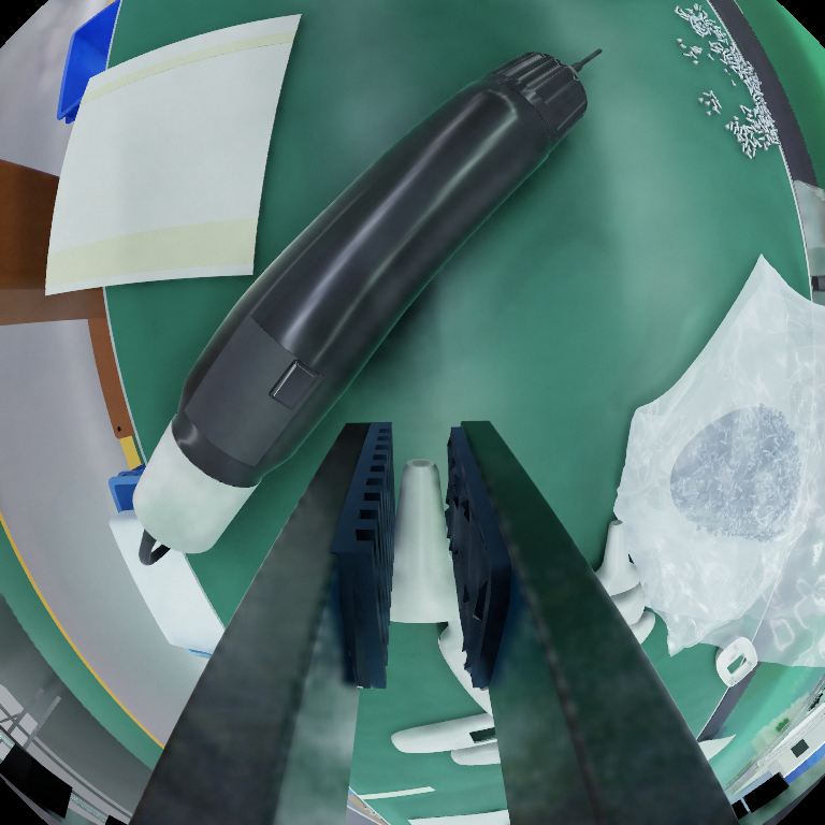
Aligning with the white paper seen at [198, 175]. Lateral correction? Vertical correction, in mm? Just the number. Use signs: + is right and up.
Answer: (-84, 90)
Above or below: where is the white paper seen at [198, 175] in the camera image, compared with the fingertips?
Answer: above
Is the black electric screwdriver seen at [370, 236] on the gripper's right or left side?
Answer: left
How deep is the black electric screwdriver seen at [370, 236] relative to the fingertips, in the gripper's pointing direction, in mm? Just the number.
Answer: 23
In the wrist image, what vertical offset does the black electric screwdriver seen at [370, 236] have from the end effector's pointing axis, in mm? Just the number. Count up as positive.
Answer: 51
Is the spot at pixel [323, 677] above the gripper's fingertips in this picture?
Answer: no
